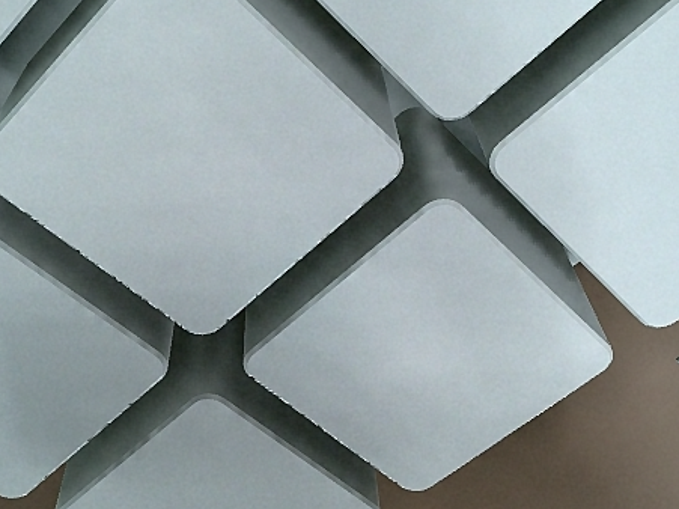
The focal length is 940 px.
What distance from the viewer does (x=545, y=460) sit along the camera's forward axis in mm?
139

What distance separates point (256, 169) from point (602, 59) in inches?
1.19

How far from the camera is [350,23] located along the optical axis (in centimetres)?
7.6

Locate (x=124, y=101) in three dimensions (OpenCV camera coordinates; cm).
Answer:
(-1.8, -1.3, 7.8)

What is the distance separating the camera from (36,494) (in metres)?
0.138

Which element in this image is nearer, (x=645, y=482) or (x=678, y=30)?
(x=678, y=30)

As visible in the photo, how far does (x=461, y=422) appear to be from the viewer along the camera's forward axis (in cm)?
10.0

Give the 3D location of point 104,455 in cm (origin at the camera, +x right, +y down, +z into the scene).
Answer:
(-2.6, 2.3, 10.4)

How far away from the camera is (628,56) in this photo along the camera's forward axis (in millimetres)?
79

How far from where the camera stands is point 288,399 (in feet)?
0.317

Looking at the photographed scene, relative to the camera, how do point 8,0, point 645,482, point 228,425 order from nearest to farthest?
point 8,0 < point 228,425 < point 645,482

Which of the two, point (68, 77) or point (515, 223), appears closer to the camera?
point (68, 77)

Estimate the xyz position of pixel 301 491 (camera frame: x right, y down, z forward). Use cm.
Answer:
(-0.4, 2.6, 10.4)

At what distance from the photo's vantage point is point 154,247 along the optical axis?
0.281ft

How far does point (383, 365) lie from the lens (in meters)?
0.095

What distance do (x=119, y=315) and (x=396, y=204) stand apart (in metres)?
0.029

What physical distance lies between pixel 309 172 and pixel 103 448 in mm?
44

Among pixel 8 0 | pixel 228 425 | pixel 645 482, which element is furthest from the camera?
pixel 645 482

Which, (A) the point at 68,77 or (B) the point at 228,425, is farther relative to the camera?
(B) the point at 228,425

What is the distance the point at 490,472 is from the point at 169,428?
6.0 cm

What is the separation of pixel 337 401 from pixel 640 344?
52 millimetres

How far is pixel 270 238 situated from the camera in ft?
0.282

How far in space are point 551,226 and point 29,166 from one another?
0.154ft
